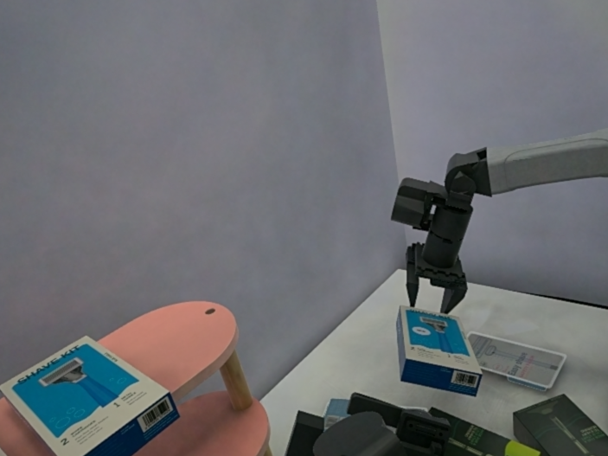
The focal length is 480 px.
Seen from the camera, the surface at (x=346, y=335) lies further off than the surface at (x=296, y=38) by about 7.6 inches.
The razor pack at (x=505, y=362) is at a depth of 35.5 inches.
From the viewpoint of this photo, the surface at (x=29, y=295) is 25.6 inches away.
